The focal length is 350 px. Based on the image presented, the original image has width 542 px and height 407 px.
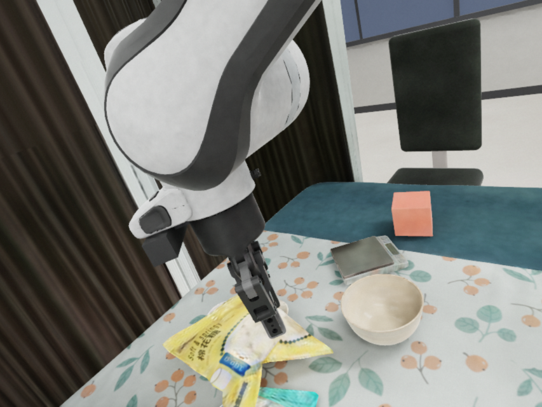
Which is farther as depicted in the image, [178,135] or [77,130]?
[77,130]

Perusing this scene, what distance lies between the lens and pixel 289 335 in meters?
0.49

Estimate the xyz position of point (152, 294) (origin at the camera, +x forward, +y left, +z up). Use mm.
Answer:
(897, 296, -228)

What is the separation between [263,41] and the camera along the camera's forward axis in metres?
0.17

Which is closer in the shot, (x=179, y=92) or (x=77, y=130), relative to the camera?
(x=179, y=92)

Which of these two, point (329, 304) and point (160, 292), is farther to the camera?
point (160, 292)

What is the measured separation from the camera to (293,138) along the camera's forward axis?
107.7 centimetres

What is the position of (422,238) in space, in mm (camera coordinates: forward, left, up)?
(688, -307, -70)

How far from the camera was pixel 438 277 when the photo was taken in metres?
0.58

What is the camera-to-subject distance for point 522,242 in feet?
1.95

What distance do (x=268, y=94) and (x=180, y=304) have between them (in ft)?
1.94

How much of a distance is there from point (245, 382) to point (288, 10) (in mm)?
431

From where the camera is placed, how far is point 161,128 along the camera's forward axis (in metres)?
0.20

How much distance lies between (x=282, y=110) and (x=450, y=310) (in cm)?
43.4

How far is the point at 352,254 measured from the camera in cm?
67.2

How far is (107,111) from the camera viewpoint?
0.21 m

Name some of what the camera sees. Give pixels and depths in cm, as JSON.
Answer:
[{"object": "beige bowl", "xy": [395, 299], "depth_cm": 53.9}, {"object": "salmon-pink cube", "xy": [418, 215], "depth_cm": 67.1}, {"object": "silver digital scale", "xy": [376, 248], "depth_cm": 66.9}, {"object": "office chair", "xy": [426, 97], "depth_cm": 140.1}]

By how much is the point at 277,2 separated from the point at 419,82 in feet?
4.68
